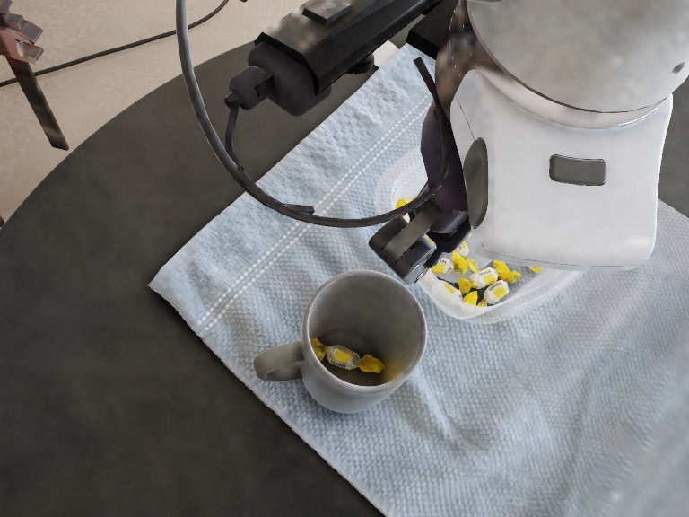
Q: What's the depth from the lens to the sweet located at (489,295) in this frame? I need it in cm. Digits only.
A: 59.4
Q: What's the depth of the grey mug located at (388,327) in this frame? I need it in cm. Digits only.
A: 53.1
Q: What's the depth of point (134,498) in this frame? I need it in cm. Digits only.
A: 49.7
